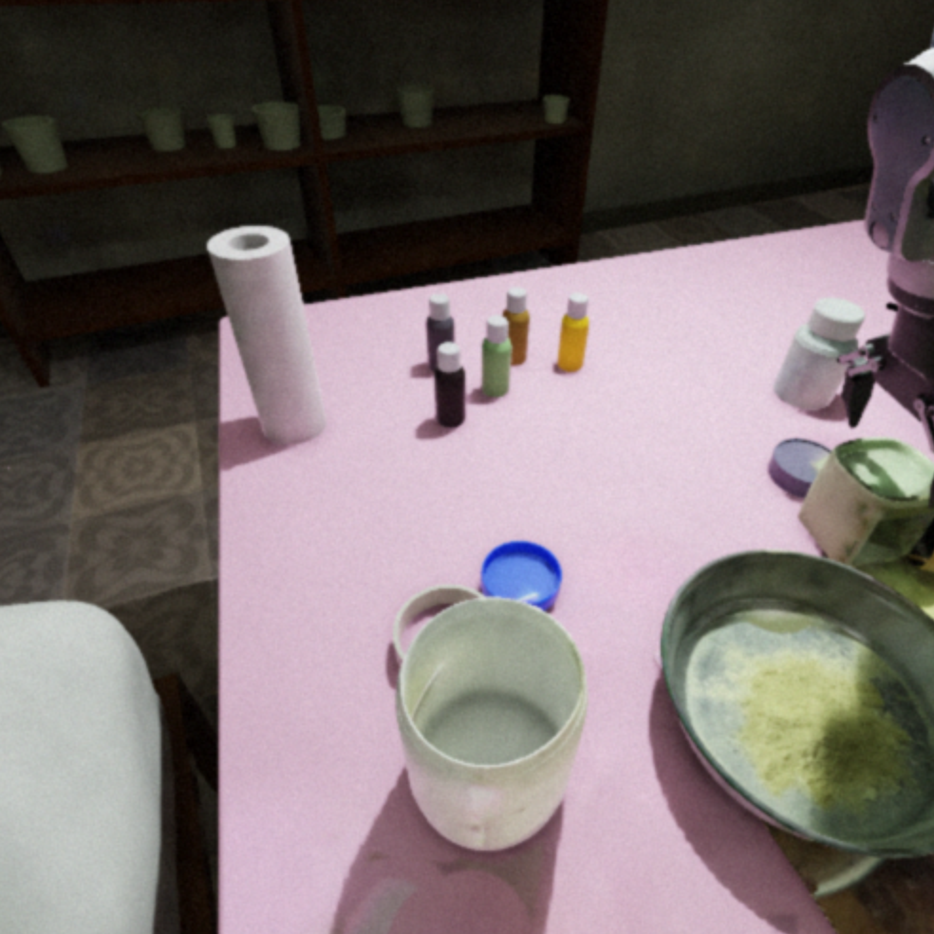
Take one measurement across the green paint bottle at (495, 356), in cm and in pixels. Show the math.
Real span ≈ 9.5 cm
Opposite edges: (494, 396), (498, 315)
Span in the image = √((498 − 494)² + (396 − 315)²) = 81 px
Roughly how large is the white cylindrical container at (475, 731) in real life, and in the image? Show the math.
Real span ≈ 15.0 cm
Opposite edges: (455, 842), (516, 599)
Span in the image = √((516 − 455)² + (842 − 599)²) = 251 px
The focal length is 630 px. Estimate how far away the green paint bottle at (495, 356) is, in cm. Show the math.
Distance = focal length × real span / span in the image = 630 × 9.5 / 81 = 73.9 cm
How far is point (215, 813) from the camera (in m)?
1.049
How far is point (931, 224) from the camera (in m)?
0.355
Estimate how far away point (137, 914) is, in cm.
46.2
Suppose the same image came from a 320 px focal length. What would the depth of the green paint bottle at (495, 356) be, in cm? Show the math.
Distance = focal length × real span / span in the image = 320 × 9.5 / 81 = 37.5 cm
